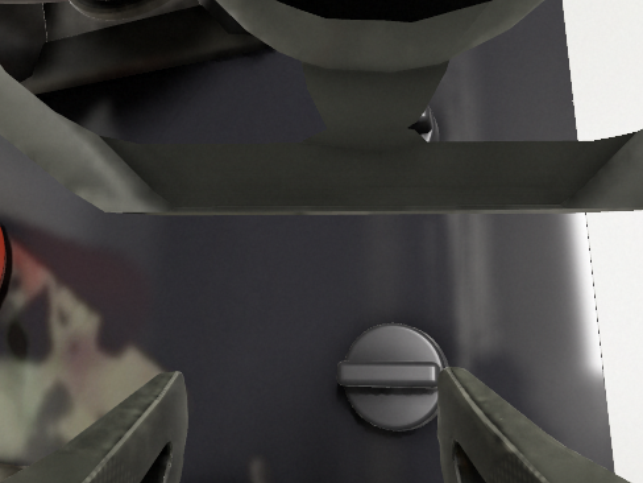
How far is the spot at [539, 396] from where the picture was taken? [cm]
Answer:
21.3 centimetres
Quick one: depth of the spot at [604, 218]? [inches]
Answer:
9.1 inches
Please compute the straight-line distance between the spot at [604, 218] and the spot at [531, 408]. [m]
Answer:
0.088 metres
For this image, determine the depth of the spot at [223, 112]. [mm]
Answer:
305 millimetres
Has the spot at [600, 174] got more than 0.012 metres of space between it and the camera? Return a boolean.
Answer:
true
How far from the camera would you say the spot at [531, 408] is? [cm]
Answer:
21.3 centimetres
